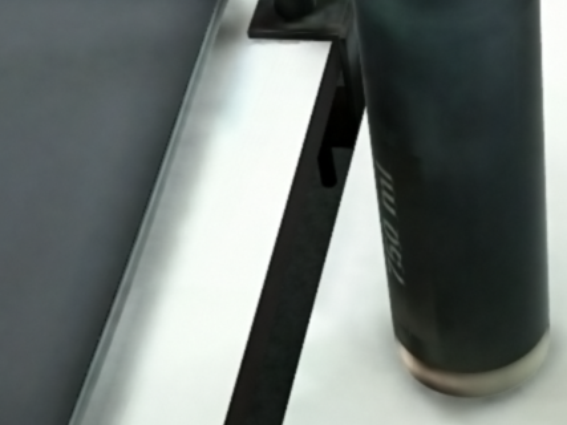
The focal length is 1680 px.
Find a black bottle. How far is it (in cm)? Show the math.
Pixel: (453, 211)
Edges: (374, 174), (544, 158)
Apparent size = √((544 - 374)² + (174 - 158)²) = 171 px
True size ≈ 6.9 cm
Distance = focal length · true size / apparent size = 1680 · 6.9 / 171 = 67.8 cm
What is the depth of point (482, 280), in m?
0.698
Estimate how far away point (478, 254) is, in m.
0.687
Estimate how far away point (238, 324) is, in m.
0.794
